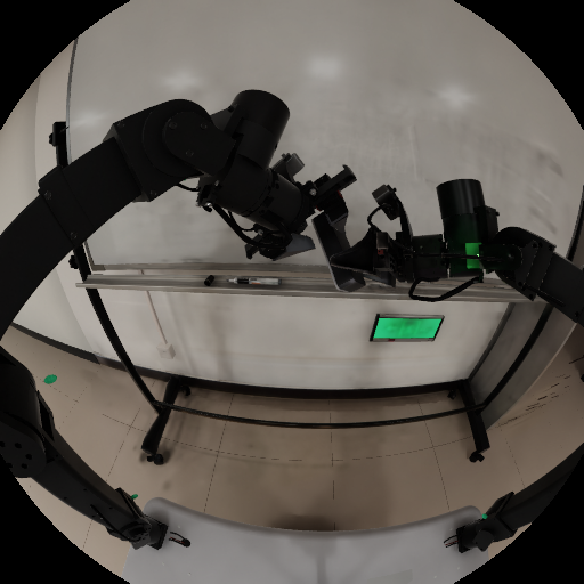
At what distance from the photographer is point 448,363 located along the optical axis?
1.140m

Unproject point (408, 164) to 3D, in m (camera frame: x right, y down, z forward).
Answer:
(0.252, -0.275, 0.399)

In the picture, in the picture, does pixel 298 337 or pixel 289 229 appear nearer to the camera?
pixel 289 229

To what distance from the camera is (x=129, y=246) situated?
1.763 feet

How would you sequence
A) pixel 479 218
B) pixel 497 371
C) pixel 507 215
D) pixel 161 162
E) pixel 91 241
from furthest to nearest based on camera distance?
pixel 497 371 → pixel 91 241 → pixel 507 215 → pixel 479 218 → pixel 161 162

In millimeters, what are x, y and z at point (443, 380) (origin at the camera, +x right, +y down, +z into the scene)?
(1008, 589, 1223)

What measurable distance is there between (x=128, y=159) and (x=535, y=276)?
1.111 feet

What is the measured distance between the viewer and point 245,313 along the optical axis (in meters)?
1.019

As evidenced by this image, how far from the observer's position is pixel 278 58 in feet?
0.958

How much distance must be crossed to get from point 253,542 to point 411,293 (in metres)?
0.489

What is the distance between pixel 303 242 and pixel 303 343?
2.747ft

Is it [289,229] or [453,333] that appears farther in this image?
[453,333]

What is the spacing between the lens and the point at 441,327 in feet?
3.306

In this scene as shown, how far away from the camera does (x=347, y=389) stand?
125.1 cm

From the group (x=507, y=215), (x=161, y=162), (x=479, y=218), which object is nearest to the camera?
(x=161, y=162)

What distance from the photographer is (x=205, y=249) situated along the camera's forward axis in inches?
21.10

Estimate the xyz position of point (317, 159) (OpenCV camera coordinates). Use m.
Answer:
(0.052, -0.271, 0.414)

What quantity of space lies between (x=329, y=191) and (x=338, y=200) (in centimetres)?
1.5

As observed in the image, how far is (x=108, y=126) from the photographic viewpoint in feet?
1.137

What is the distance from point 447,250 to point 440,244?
13mm

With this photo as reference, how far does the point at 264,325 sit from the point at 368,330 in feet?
1.616

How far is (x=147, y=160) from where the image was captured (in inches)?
4.21

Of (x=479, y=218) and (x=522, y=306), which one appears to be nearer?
(x=479, y=218)
